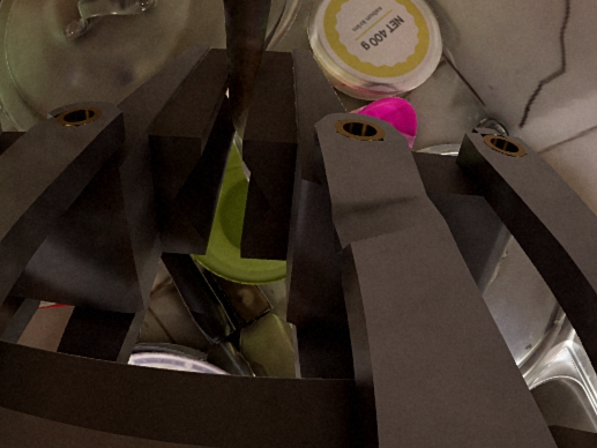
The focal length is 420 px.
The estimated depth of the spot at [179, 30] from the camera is 0.22 metres.
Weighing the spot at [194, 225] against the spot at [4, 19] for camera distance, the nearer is the spot at [194, 225].
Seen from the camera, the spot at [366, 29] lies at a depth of 0.32 metres.
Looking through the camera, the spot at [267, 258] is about 0.07 metres away.
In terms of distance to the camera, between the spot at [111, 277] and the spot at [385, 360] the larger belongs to the spot at [111, 277].
